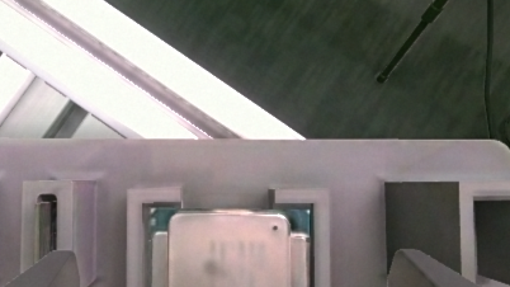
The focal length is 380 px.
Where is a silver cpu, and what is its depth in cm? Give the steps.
Location: (240, 269)
Edge pixels: (147, 279), (309, 279)
Span in pixels = 309 − 147 = 162 px
Real span ≈ 5.2 cm
Depth = focal length × real span / span in pixels = 380 × 5.2 / 162 = 12.2 cm
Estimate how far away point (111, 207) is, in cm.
13.4
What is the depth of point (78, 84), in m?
0.143
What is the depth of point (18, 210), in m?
0.134
